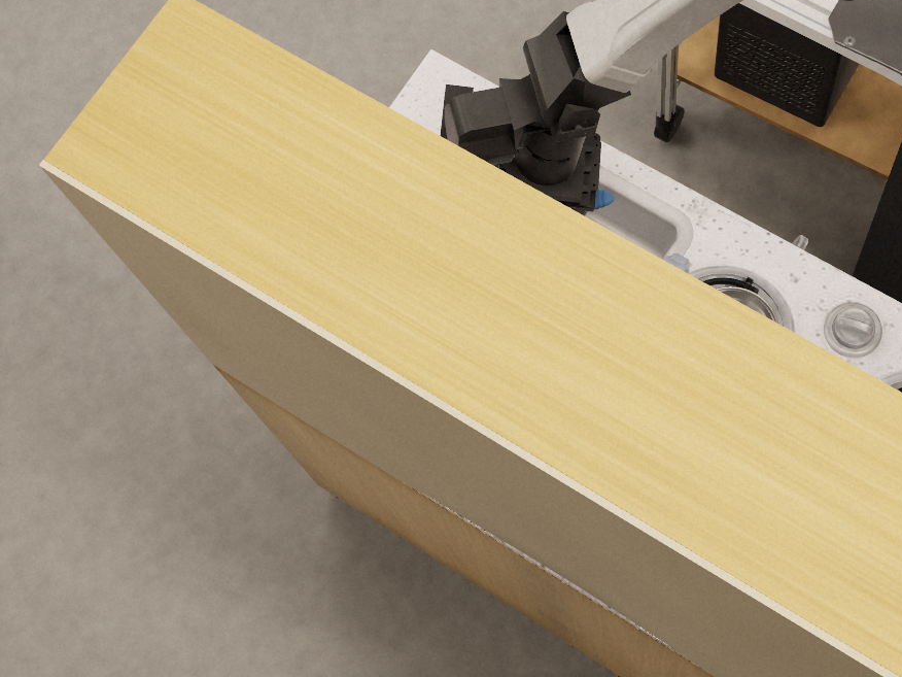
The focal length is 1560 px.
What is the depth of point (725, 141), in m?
2.207
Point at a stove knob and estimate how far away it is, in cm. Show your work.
Pixel: (860, 327)
Endpoints: (833, 327), (874, 327)
Size in pixels = 874 - 833 = 41 px
Actual size ~ 3.8 cm
Depth = focal length * actual size / size in pixels = 1560 * 3.8 / 41 = 144.6 cm
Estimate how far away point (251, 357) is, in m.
1.295
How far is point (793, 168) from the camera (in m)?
2.186
